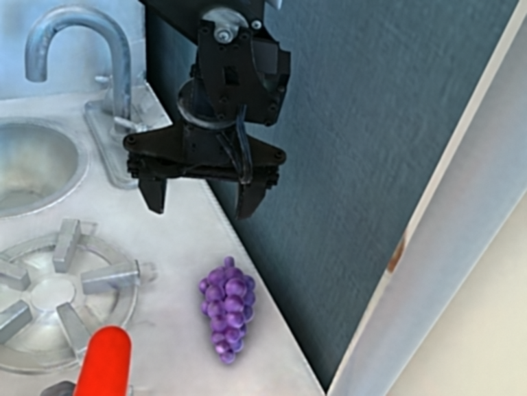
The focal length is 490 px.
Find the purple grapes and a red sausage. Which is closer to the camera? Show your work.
Purple grapes: pixel (237, 294), depth ≈ 39.2 cm
Red sausage: pixel (108, 354), depth ≈ 24.6 cm
Compare the depths: 24.6 < 39.2
Answer: red sausage
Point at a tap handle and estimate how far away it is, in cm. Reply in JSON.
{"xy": [143, 127], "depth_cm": 49.6}
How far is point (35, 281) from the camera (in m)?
0.41
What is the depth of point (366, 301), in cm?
35.4
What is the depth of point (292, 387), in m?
0.38
